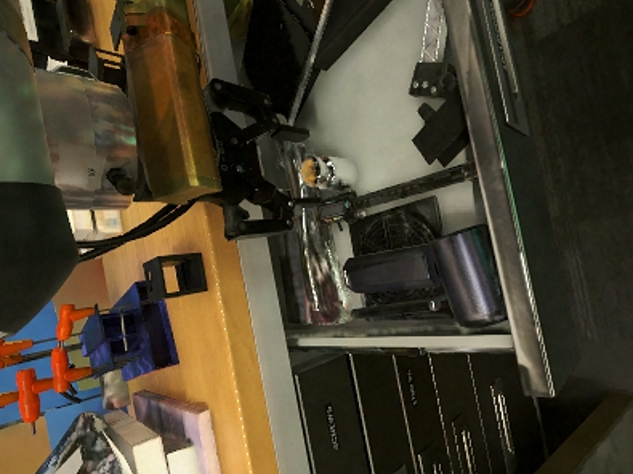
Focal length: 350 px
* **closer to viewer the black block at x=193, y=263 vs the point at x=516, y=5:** The black block at x=193, y=263
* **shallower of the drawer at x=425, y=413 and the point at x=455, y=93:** The point at x=455, y=93
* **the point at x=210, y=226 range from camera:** 0.408 metres
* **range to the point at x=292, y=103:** 0.473 metres
